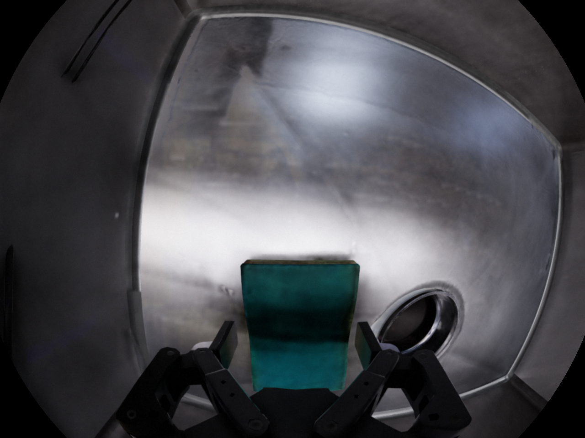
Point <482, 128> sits 142 mm from the camera.
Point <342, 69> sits 140 mm from the camera.
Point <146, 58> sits 107 mm from the camera.
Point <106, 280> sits 115 mm from the camera.
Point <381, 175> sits 148 mm from the camera.
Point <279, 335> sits 134 mm from the camera.
